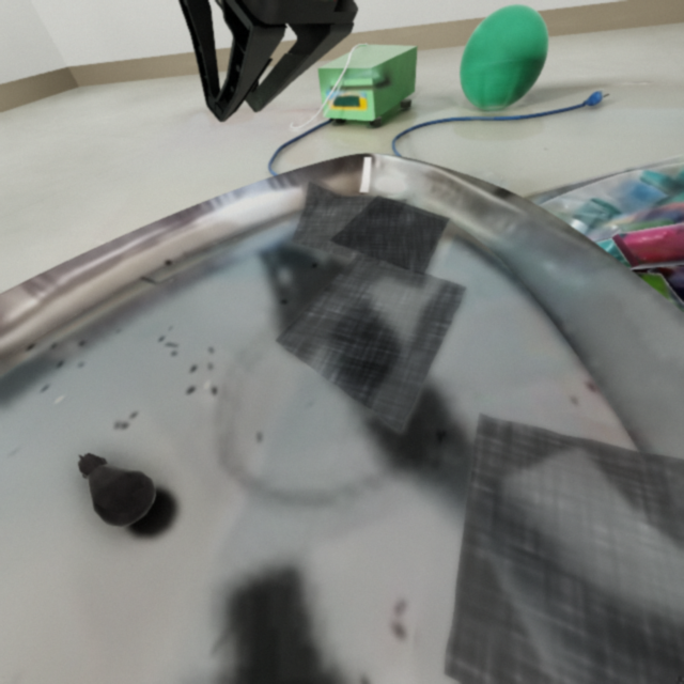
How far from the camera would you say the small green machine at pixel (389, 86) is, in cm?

80.3 cm.

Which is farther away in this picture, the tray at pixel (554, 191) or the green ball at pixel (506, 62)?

Looks like the green ball.

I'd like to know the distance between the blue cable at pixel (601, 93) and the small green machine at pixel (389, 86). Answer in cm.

It comes to 48.3 cm.

